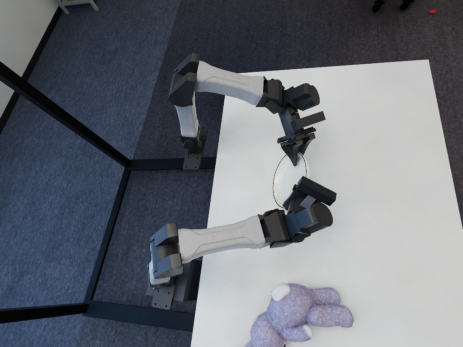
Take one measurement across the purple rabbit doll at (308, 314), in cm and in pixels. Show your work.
Physical size ≈ 24.7 cm
Endpoints: (259, 314), (352, 314)
Size in pixels = 352 − 259 = 93 px
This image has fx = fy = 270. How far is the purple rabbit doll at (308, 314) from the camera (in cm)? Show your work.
Distance = focal length × physical size ÷ size in pixels = 270 × 24.7 ÷ 93 = 71.7 cm
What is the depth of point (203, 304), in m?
0.89
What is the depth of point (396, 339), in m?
0.75
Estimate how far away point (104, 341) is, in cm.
166.3
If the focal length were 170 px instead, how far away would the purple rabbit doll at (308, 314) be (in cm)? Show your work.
Distance = focal length × physical size ÷ size in pixels = 170 × 24.7 ÷ 93 = 45.2 cm
